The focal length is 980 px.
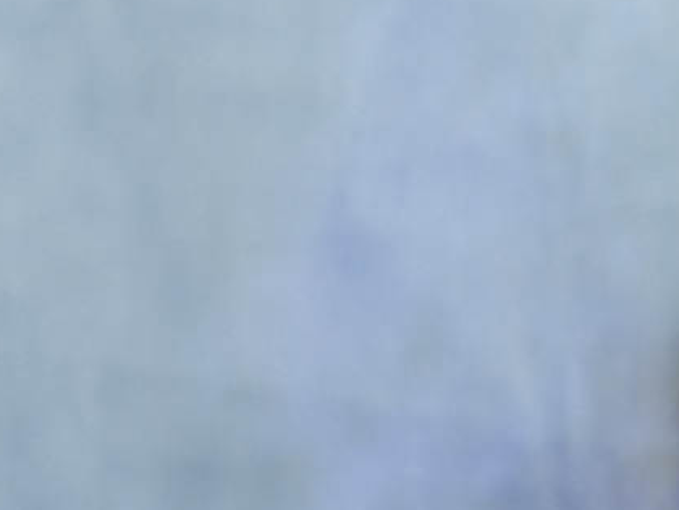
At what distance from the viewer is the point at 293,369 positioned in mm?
66

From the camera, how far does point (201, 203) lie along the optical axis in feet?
0.221

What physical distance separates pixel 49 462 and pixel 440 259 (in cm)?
3.0

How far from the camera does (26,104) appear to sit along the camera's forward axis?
0.068 metres

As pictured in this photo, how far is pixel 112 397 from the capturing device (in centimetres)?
6.6

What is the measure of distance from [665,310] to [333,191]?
0.025 meters

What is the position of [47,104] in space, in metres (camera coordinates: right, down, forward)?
(-0.020, -0.010, 0.068)

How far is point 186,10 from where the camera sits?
6.8 centimetres

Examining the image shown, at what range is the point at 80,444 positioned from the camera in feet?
0.213

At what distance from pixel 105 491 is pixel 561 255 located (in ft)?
0.115

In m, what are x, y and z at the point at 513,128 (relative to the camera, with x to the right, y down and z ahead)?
(0.012, -0.009, 0.069)

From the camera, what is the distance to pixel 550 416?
2.63 inches

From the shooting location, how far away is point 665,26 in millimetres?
72

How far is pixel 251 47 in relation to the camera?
6.8cm

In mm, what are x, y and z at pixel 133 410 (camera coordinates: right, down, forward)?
(-14, 10, 66)

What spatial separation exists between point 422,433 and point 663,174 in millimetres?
25
